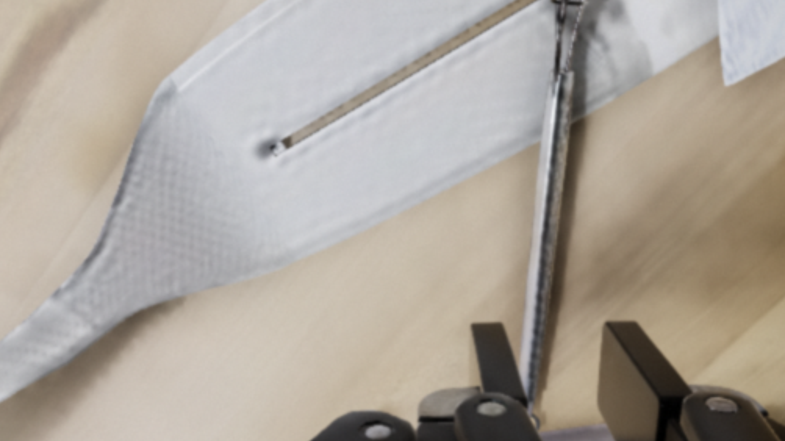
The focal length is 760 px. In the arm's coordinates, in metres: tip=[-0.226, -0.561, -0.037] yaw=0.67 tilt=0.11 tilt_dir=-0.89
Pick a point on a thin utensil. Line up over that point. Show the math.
Thin utensil: at (540, 271)
Going straight down, the gripper lands at: (517, 270)
Gap right in the image ≈ 0.005 m
Gap up in the image ≈ 0.004 m
Image right, in the arm's axes = (cos(yaw), sin(yaw)) = (cos(0.67), sin(0.67)) = (0.784, 0.621)
Image up, in the arm's axes = (-sin(yaw), cos(yaw)) = (-0.621, 0.784)
Move = gap right * image right + gap up * image up = 0.005 * (0.784, 0.621) + 0.004 * (-0.621, 0.784) = (0.001, 0.006) m
Target = tip + move = (-0.226, -0.561) + (0.001, 0.006) = (-0.225, -0.555) m
Distance to move = sqrt(0.001^2 + 0.006^2) = 0.006 m
Lined up before the move (within 0.02 m)? 0.006 < 0.02, so yes
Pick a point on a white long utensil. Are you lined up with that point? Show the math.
White long utensil: at (240, 222)
Going straight down, the gripper lands at: (517, 270)
Gap right in the image ≈ -0.075 m
Gap up in the image ≈ 0.017 m
Image right, in the arm's axes = (cos(yaw), sin(yaw)) = (cos(0.67), sin(0.67)) = (0.784, 0.621)
Image up, in the arm's axes = (-sin(yaw), cos(yaw)) = (-0.621, 0.784)
Move = gap right * image right + gap up * image up = -0.075 * (0.784, 0.621) + 0.017 * (-0.621, 0.784) = (-0.069, -0.033) m
Target = tip + move = (-0.226, -0.561) + (-0.069, -0.033) = (-0.295, -0.594) m
Distance to move = sqrt((-0.069)^2 + (-0.033)^2) = 0.076 m
Lined up (within 0.02 m)? 0.076 >= 0.02, so no
